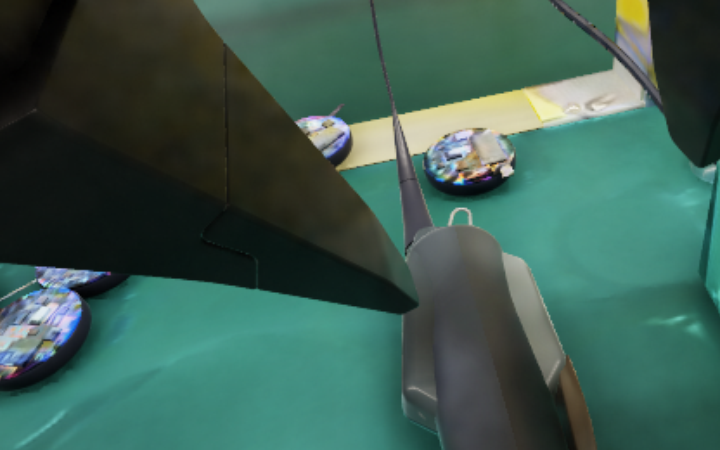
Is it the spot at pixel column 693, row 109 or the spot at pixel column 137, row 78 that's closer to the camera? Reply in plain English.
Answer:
It's the spot at pixel column 137, row 78.
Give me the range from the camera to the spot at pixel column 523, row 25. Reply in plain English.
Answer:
The camera is 43.0 centimetres from the spot at pixel column 523, row 25.
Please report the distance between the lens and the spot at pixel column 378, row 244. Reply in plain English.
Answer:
Looks like 10.1 centimetres.
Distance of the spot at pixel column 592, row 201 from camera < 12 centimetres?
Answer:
no
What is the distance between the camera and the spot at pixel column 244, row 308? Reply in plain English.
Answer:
Roughly 26.3 centimetres from the viewpoint.
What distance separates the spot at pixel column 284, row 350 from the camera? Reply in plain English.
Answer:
Roughly 24.0 centimetres.
